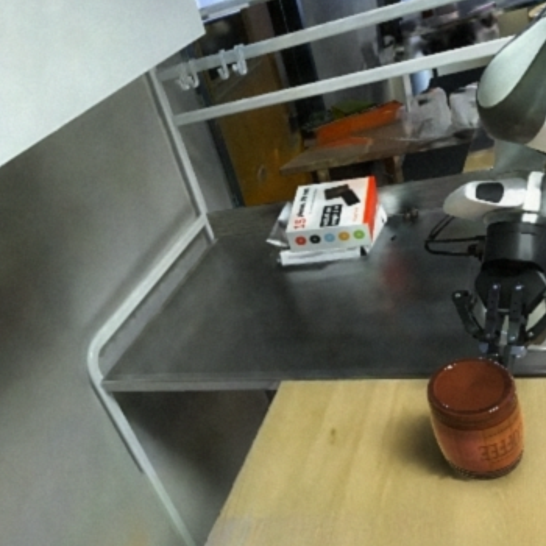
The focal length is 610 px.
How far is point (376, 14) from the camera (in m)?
1.095
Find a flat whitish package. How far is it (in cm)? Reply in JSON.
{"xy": [276, 256], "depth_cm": 125.6}
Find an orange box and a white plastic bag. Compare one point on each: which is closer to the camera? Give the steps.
Orange box: at (367, 122), depth ≈ 199.0 cm
White plastic bag: at (429, 119), depth ≈ 175.0 cm
Depths: 175.0 < 199.0
Closer: white plastic bag
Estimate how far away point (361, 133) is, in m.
2.009
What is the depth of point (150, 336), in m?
1.185
